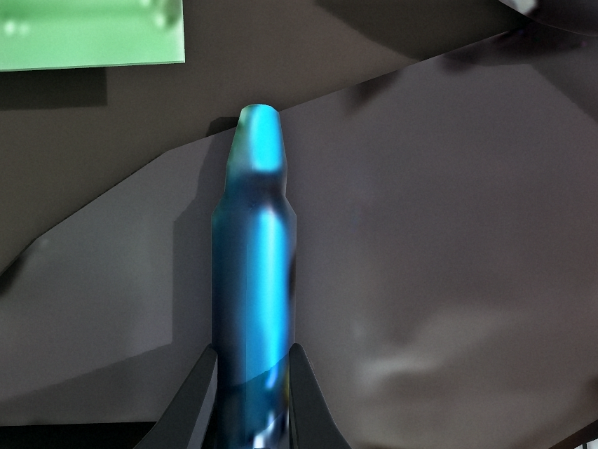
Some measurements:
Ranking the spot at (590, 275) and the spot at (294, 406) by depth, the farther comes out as the spot at (590, 275).
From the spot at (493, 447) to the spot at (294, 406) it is 0.071 m.
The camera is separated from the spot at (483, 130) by 0.139 m.
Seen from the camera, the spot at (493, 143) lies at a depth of 0.139 m.
